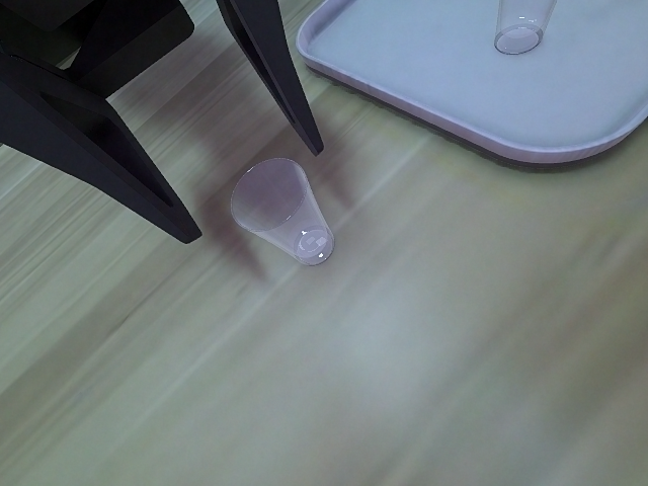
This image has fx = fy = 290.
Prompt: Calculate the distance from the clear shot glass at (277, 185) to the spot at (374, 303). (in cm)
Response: 7 cm.

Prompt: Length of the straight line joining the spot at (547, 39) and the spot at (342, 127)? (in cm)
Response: 12 cm.

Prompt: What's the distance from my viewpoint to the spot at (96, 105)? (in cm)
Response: 12 cm.

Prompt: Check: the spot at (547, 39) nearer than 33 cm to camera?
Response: Yes.

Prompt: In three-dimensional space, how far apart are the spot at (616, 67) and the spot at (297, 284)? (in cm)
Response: 19 cm.

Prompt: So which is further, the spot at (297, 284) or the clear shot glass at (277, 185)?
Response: The spot at (297, 284).

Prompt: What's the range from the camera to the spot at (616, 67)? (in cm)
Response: 14 cm.

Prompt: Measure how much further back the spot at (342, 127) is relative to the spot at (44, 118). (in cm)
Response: 11 cm.

